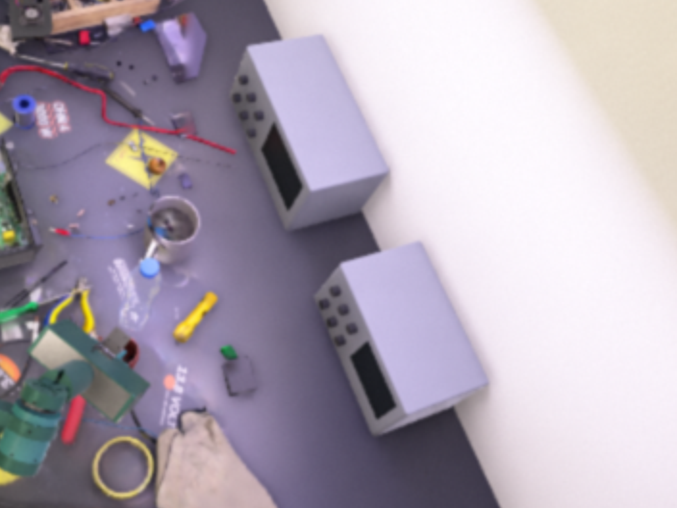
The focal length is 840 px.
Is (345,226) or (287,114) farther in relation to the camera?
(345,226)

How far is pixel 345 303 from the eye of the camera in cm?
139.9

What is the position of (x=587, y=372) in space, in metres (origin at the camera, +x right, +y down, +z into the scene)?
(0.335, 0.157, 1.183)

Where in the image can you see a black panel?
[35, 25]

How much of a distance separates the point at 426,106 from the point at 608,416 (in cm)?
52.9

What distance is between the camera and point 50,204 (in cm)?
141.6

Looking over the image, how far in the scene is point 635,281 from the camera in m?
1.061

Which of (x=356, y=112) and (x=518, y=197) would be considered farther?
(x=356, y=112)

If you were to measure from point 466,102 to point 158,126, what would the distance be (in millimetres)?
606

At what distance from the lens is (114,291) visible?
1392 mm

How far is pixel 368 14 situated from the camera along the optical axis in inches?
55.91

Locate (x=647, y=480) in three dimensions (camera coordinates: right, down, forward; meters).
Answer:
(0.393, 0.287, 1.140)

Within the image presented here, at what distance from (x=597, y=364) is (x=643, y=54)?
0.424 metres

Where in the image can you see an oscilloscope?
[289, 81]

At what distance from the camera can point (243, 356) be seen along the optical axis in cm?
142.0

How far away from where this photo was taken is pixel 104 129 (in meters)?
1.508

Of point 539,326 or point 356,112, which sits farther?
point 356,112

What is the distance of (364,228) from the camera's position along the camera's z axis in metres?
1.602

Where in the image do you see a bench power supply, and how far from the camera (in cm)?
[404,306], 138.5 cm

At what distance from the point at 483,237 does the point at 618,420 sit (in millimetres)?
318
